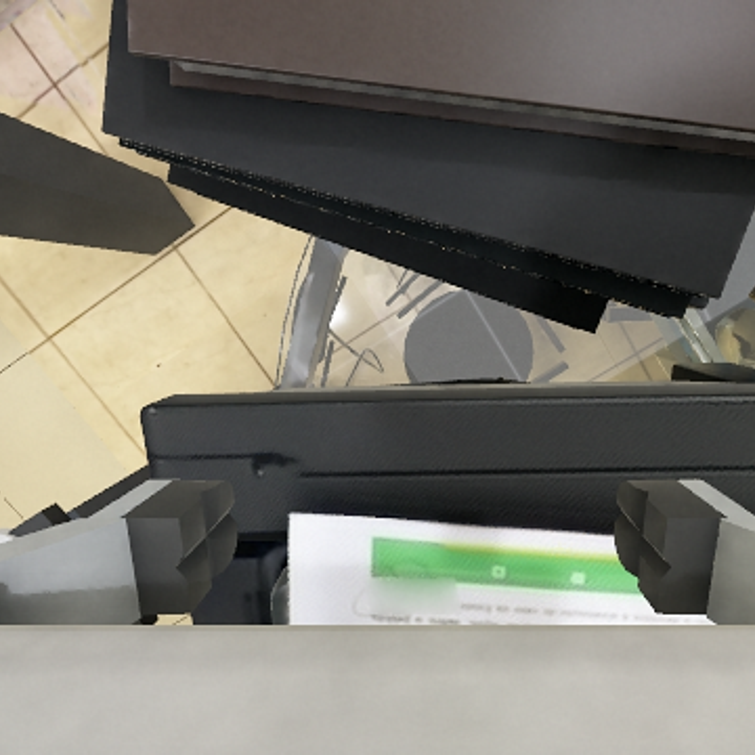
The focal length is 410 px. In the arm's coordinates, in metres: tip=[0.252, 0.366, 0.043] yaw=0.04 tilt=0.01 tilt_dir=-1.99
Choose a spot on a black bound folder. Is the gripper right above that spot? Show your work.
Black bound folder: at (460, 175)
Going straight down, the gripper lands at: (430, 413)
Offset right in the image ≈ 0.014 m
Offset up in the image ≈ 0.098 m
Image right, in the arm's axes = (cos(yaw), sin(yaw)) = (cos(0.04), sin(0.04)) = (0.999, 0.040)
Image up, in the arm's axes = (-sin(yaw), cos(yaw)) = (-0.040, 0.999)
Move = offset right × image right + offset up × image up = 0.014 × (0.999, 0.040) + 0.098 × (-0.040, 0.999) = (0.010, 0.098) m
Goal = tip + move = (0.252, 0.366) + (0.010, 0.098) = (0.262, 0.464) m
Length of the move = √(0.010² + 0.098²) = 0.099 m
Lined up (within 0.02 m)? 0.099 ≥ 0.02, so no
